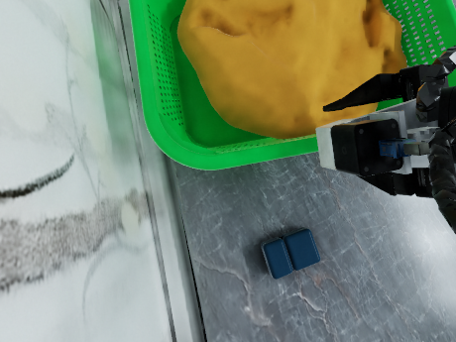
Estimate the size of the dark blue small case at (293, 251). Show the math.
Actual span ≈ 6.4 cm
Edges: (265, 262), (315, 243)
Span in the image = √((315 - 265)² + (262 - 243)²) = 53 px
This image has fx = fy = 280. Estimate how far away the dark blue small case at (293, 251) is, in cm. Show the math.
Depth = focal length · actual span / span in the image = 280 · 6.4 / 53 = 33.8 cm
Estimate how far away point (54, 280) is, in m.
0.16
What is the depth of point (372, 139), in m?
0.16
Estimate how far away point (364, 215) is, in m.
0.37
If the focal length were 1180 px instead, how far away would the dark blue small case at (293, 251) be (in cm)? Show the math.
Depth = focal length · actual span / span in the image = 1180 · 6.4 / 53 = 142.5 cm
